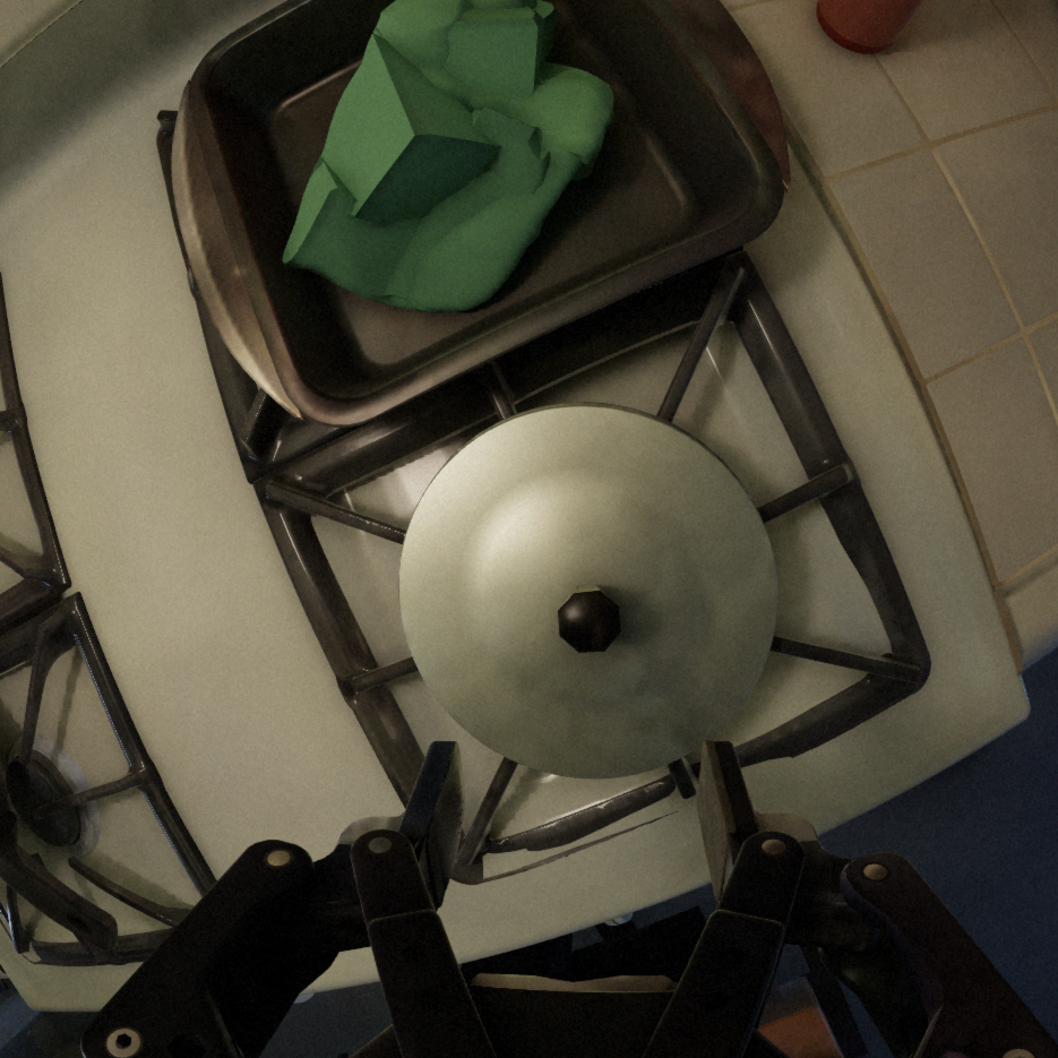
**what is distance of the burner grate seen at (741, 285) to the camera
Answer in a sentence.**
The estimated depth of the burner grate seen at (741, 285) from the camera is 304 millimeters.

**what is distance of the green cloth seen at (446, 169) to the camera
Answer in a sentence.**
The estimated depth of the green cloth seen at (446, 169) from the camera is 232 millimeters.

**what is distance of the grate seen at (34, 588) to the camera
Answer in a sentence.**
The estimated depth of the grate seen at (34, 588) from the camera is 314 millimeters.

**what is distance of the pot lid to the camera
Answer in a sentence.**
The estimated depth of the pot lid from the camera is 265 millimeters.

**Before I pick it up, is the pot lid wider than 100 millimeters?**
Yes

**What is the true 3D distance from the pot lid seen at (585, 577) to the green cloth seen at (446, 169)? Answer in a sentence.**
From the pot lid seen at (585, 577) to the green cloth seen at (446, 169) it is 162 millimeters.

